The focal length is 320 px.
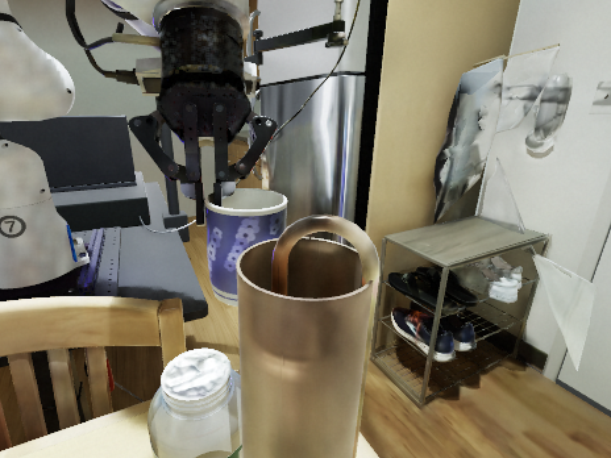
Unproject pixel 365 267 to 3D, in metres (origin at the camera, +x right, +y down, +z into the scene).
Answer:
(0.018, 0.012, 0.104)

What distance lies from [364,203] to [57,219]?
1.035 m

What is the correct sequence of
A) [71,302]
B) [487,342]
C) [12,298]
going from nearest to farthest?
[71,302], [12,298], [487,342]

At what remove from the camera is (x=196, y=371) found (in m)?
0.242

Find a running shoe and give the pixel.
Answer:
(404,320)

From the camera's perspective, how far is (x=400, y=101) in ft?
4.074

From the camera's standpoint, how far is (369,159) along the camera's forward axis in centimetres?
126.6

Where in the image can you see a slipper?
(398, 279)

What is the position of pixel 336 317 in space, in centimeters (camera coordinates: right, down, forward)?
(0.8, 2.6, 9.6)

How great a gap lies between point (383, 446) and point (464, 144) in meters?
1.194

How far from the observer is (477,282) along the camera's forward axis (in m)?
1.359

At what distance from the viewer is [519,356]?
5.357 feet

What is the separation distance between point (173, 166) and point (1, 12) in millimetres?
487

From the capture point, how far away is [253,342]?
0.104 metres

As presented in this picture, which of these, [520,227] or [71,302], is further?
[520,227]

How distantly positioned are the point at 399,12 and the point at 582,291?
47.27 inches

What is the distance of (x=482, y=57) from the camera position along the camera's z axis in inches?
54.38

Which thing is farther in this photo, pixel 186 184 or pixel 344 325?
pixel 186 184

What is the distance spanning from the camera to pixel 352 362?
0.107 metres
